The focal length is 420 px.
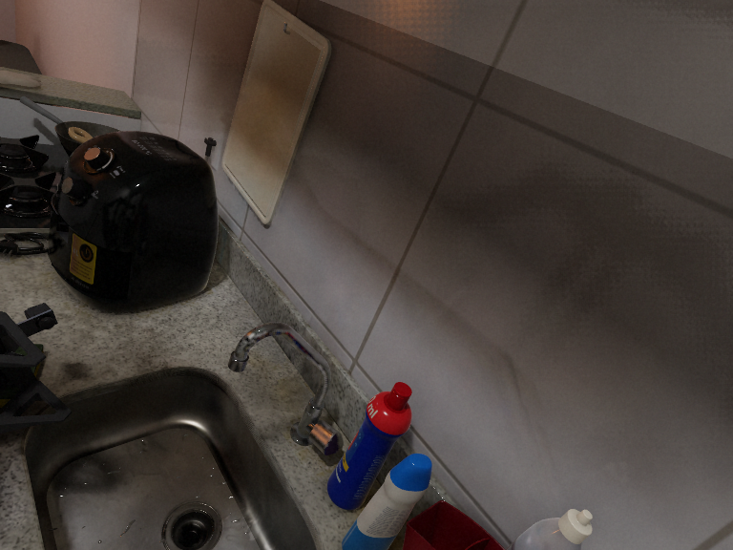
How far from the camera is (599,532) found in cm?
46.7

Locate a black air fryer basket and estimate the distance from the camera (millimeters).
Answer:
(70, 253), 768 millimeters

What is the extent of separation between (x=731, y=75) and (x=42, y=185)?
4.226 feet

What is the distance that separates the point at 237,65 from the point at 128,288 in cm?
55.3

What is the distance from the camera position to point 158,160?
0.764 meters

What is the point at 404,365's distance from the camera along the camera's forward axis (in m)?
0.660

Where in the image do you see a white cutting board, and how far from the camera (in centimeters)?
(254, 141), 91.4 centimeters

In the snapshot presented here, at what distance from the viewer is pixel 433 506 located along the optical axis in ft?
1.931

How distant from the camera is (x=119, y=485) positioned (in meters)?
0.691

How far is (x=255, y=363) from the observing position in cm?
83.0

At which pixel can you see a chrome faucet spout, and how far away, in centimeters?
(254,334), 51.2 centimeters

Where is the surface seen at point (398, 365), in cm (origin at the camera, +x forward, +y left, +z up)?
(66.9, -5.1, -14.4)

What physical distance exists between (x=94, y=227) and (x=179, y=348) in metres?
0.258

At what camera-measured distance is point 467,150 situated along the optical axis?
0.549 meters

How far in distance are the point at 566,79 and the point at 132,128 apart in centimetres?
146.5

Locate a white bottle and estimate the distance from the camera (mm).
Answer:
[377,532], 552 mm

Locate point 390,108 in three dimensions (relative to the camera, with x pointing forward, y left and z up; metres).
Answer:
(0.638, -0.037, 0.253)

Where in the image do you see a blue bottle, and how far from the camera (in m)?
[374, 432], 0.564 m

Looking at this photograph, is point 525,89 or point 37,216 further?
point 37,216

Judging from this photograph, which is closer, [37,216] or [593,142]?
[593,142]

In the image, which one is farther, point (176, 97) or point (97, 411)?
point (176, 97)

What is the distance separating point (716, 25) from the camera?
0.364m
